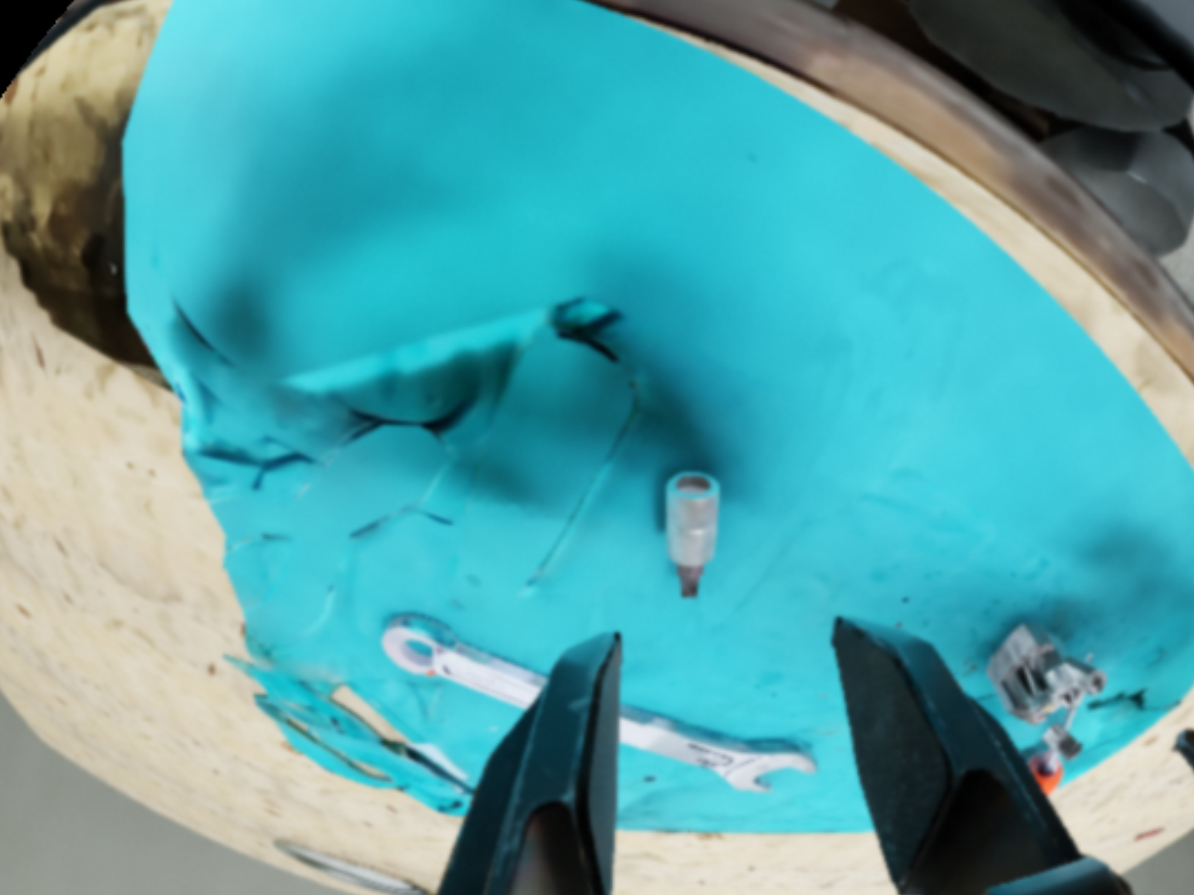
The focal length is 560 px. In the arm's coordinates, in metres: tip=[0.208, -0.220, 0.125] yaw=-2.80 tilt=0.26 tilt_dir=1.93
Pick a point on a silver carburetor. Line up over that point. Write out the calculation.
Silver carburetor: pixel (1014, 671)
Where the gripper would land: (714, 536)
Error right in the image ≈ 0.110 m
Error up in the image ≈ -0.061 m
Image right, in the arm's axes = (cos(yaw), sin(yaw)) = (cos(-2.80), sin(-2.80)) = (-0.942, -0.335)
Image up, in the arm's axes = (-sin(yaw), cos(yaw)) = (0.335, -0.942)
Move = error right × image right + error up × image up = 0.110 × (-0.942, -0.335) + (-0.061) × (0.335, -0.942) = (-0.124, 0.021) m
New position = tip + move = (0.208, -0.220) + (-0.124, 0.021) = (0.084, -0.199) m
Length of the move = √((-0.124)² + 0.021²) = 0.126 m
Lined up already (within 0.02 m)? 0.126 ≥ 0.02, so no
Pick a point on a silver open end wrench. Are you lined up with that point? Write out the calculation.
Silver open end wrench: pixel (700, 751)
Where the gripper would land: (714, 536)
Error right in the image ≈ -0.001 m
Error up in the image ≈ -0.106 m
Image right, in the arm's axes = (cos(yaw), sin(yaw)) = (cos(-2.80), sin(-2.80)) = (-0.942, -0.335)
Image up, in the arm's axes = (-sin(yaw), cos(yaw)) = (0.335, -0.942)
Move = error right × image right + error up × image up = -0.001 × (-0.942, -0.335) + (-0.106) × (0.335, -0.942) = (-0.035, 0.100) m
New position = tip + move = (0.208, -0.220) + (-0.035, 0.100) = (0.173, -0.120) m
Length of the move = √((-0.035)² + 0.100²) = 0.106 m
Lined up (within 0.02 m)? 0.106 ≥ 0.02, so no
